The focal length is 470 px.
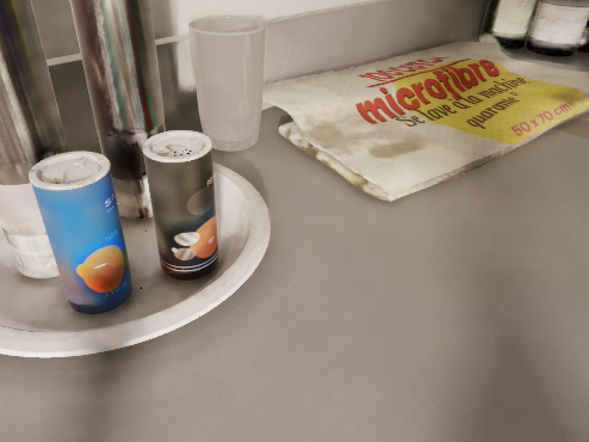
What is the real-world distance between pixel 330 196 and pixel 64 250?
22.4 cm

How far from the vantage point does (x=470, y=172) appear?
0.452 meters

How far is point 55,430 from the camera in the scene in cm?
22.4

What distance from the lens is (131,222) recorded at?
0.359 metres

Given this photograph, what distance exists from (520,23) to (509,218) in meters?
0.575

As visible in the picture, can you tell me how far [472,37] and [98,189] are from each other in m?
0.852

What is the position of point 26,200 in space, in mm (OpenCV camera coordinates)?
(-158, -12, 270)

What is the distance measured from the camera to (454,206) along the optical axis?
40.2 centimetres

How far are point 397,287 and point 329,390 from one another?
3.73 inches

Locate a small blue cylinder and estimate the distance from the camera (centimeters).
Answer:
[86, 269], 25.9 centimeters

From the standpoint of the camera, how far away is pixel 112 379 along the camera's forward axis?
0.248 metres

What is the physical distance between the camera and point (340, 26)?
0.599m

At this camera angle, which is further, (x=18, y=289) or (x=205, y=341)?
(x=18, y=289)

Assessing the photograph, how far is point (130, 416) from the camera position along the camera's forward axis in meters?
0.232

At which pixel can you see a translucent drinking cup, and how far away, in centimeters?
(216,45), 40.2 centimeters

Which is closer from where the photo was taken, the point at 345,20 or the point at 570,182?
the point at 570,182

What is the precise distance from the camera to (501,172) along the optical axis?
45.5 centimetres

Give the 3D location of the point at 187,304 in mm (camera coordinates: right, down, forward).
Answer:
(-61, 47, 268)

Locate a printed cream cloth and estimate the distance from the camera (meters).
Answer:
(374,112), 0.526 meters

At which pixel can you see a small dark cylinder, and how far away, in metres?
[190,183], 0.267 metres

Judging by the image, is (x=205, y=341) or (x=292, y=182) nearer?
(x=205, y=341)
